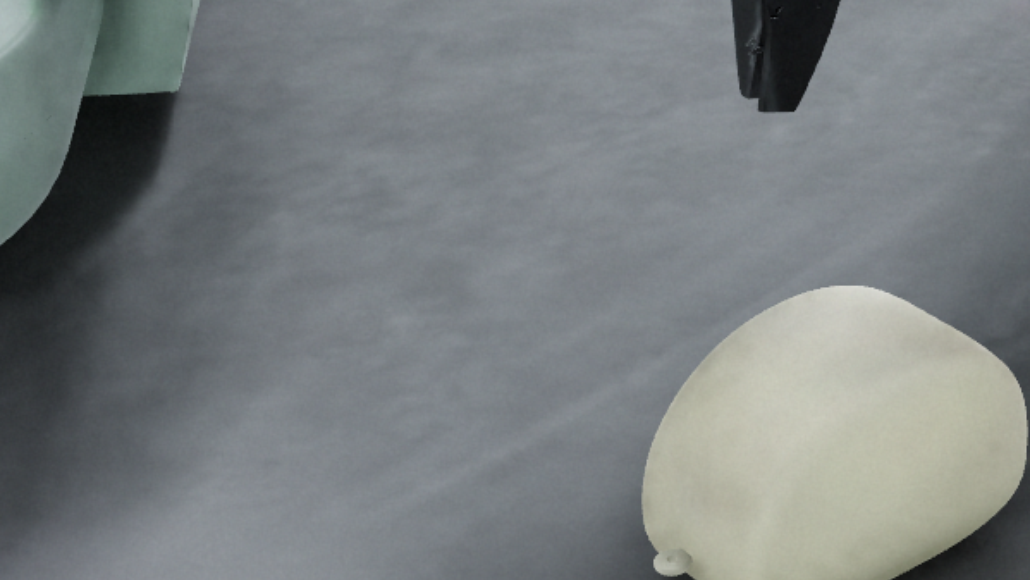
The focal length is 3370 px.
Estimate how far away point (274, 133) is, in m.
0.697
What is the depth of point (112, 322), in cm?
63.8
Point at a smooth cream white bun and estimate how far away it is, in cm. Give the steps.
Pixel: (826, 393)
Endpoints: (648, 538), (997, 357)
Apparent size = √((997 - 648)² + (538 - 357)²) = 393 px
Actual size ≈ 6.5 cm
Depth = focal length × actual size / apparent size = 3370 × 6.5 / 393 = 55.7 cm
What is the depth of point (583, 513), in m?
0.585
